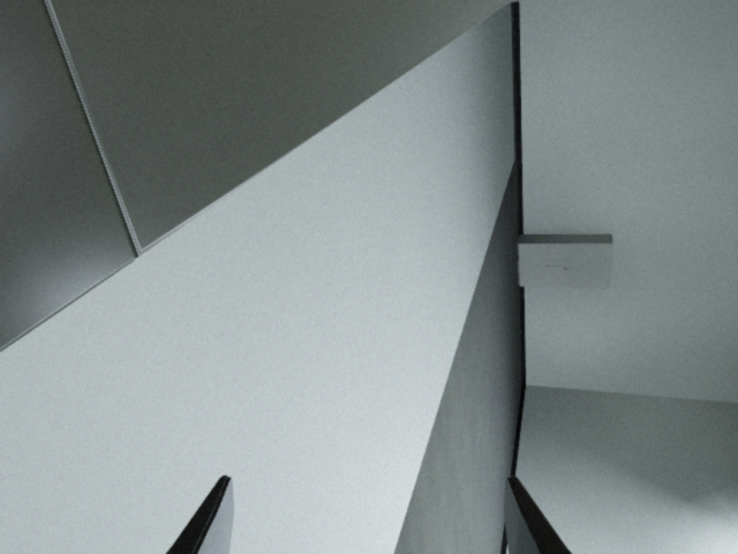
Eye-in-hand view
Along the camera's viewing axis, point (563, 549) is 5 inches out.
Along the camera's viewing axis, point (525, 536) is 5 inches out.
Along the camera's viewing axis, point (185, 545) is 5 inches out.
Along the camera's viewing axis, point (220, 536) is 5 inches out.
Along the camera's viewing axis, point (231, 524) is 6 inches out.
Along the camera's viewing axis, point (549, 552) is 5 inches out.
